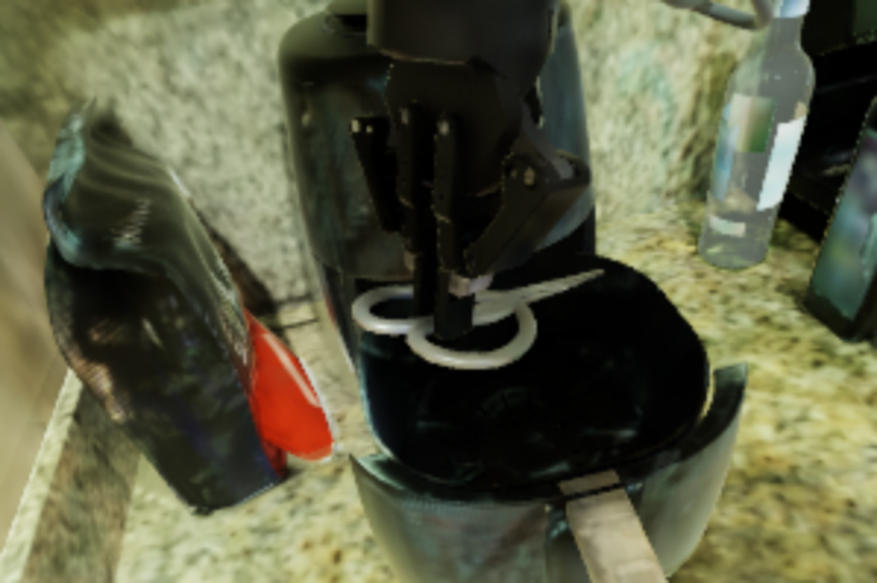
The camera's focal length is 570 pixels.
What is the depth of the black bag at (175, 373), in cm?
45.9
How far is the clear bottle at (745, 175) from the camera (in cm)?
54.3
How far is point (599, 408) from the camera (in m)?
0.49
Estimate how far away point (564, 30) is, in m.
0.40
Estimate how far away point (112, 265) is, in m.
0.38
